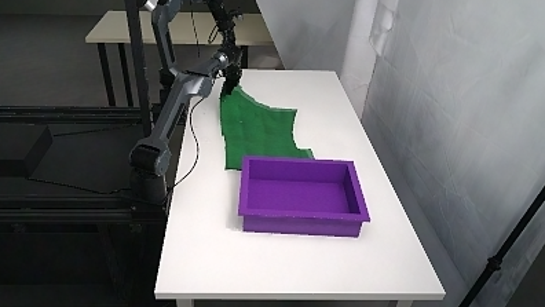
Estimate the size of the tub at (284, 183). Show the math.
Actual span ≈ 34.7 cm
Edges: (239, 193), (364, 199)
Span in pixels = √((364 - 239)² + (199 - 193)²) = 125 px
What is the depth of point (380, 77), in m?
2.017
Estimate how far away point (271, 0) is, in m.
1.973
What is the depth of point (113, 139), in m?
1.551
